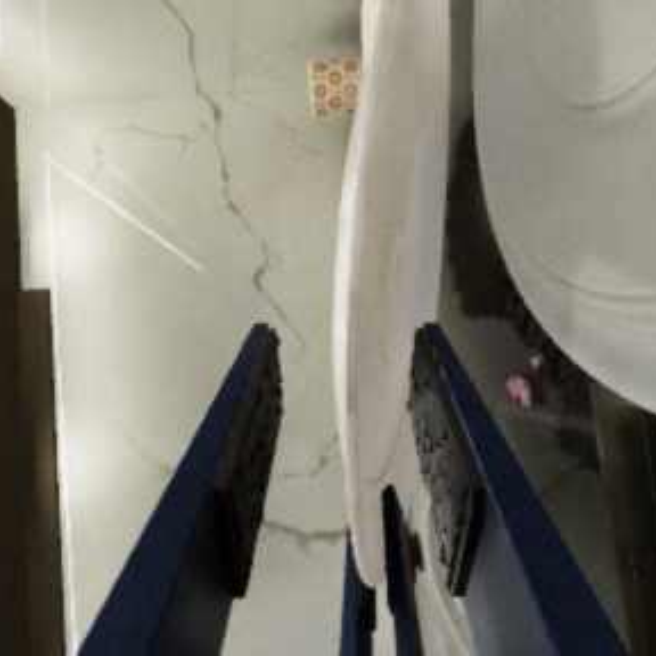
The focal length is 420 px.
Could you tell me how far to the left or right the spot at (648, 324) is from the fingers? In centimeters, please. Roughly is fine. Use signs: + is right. 9
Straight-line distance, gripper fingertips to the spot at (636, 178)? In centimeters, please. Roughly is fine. 10
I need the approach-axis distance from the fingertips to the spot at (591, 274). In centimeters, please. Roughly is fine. 5
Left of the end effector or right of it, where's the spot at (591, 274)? right
